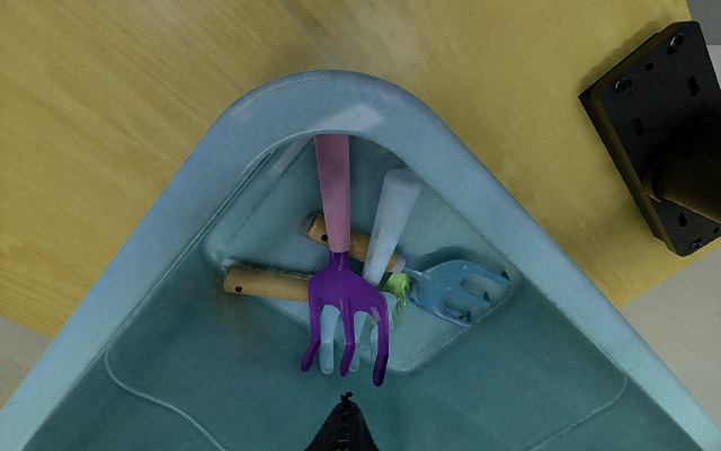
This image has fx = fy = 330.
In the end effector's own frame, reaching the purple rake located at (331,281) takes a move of 2.0 centimetres to the left, 1.3 centimetres down and 16.2 centimetres forward.
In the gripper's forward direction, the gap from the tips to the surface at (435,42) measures 15.2 centimetres.
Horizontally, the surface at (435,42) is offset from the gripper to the right.
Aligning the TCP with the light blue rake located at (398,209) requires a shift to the right.
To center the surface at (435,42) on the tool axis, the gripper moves 5.7 centimetres to the right and 16.7 centimetres up.
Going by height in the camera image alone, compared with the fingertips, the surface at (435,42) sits higher.
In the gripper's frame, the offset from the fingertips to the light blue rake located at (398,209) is 3.0 centimetres to the right, 5.5 centimetres up and 11.8 centimetres forward.
